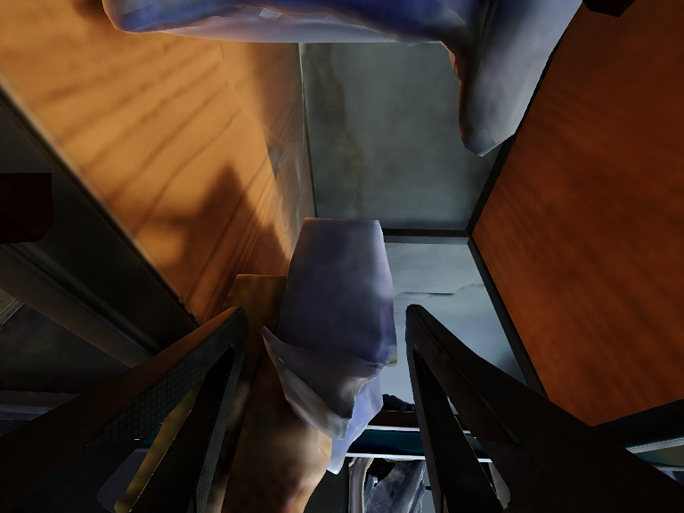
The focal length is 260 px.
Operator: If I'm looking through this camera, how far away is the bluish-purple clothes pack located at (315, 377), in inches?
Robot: Approximately 2.5 in
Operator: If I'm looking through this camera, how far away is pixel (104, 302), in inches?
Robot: Approximately 2.7 in
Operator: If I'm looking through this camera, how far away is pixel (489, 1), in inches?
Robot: Approximately 1.4 in
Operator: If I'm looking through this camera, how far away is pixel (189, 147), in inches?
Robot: Approximately 4.1 in
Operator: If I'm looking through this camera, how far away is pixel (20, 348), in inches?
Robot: Approximately 15.4 in
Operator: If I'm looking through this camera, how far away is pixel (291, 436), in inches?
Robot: Approximately 3.8 in
